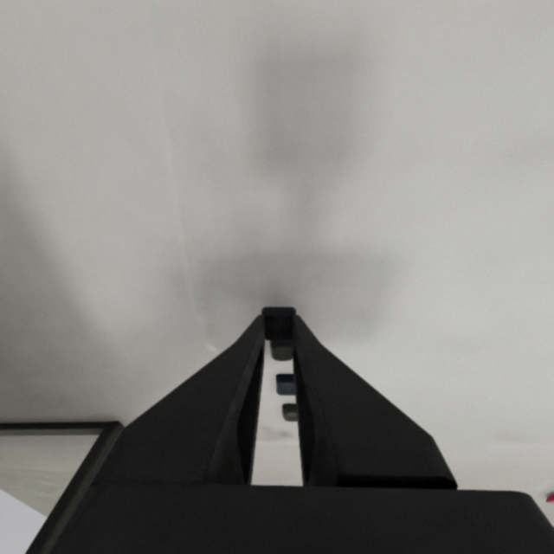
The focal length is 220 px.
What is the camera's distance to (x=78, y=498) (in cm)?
16.2

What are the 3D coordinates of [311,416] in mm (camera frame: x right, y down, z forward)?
(13, 54, 86)

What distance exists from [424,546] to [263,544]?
22 mm

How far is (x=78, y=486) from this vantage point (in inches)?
6.50

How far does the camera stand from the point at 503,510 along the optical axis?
0.104ft

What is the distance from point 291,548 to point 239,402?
0.098 feet

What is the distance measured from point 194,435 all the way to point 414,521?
0.036 meters

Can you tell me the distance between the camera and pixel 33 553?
13.8 centimetres

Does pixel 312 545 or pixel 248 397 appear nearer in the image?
pixel 312 545

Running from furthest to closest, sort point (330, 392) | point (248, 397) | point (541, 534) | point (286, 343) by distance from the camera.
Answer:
point (286, 343) > point (248, 397) > point (330, 392) > point (541, 534)

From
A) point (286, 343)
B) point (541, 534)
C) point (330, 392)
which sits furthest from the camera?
point (286, 343)

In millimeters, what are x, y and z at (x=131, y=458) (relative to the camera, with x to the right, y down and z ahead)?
(-24, 30, 37)

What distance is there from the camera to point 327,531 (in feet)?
0.101

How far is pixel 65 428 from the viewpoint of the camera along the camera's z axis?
0.201 m

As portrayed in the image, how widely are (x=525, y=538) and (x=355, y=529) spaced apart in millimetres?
22

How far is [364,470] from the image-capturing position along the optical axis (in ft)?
0.116

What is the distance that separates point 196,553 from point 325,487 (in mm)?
19

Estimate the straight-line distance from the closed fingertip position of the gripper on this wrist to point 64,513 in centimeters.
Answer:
20.5

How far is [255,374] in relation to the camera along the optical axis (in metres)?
0.097

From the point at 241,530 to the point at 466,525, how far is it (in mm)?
31

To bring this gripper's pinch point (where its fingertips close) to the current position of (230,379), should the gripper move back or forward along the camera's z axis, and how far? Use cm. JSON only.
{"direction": "back", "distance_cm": 5.8}

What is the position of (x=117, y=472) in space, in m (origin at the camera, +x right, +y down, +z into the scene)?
(-0.025, 0.031, 0.035)

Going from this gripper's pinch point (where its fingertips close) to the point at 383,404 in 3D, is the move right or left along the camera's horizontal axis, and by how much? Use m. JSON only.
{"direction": "right", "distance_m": 0.022}

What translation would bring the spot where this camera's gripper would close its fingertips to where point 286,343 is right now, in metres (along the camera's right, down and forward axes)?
(0.005, 0.019, 0.029)

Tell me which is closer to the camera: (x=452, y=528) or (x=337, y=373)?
(x=452, y=528)

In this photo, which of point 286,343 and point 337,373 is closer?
point 337,373

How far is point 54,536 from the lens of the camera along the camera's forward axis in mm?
146
